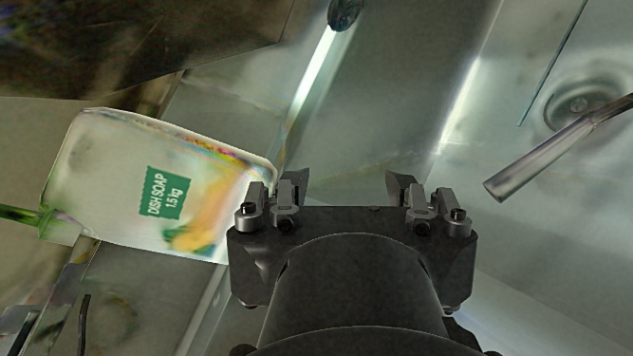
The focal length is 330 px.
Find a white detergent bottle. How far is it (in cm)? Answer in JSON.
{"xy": [154, 177], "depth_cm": 37.8}
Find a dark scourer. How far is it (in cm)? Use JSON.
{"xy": [338, 14], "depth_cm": 45.4}
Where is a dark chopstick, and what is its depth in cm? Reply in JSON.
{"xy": [574, 22], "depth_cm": 44.4}
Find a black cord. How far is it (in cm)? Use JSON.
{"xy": [85, 298], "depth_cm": 42.3}
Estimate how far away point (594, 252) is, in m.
0.329
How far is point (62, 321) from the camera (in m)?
0.398
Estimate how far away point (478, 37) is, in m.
0.567
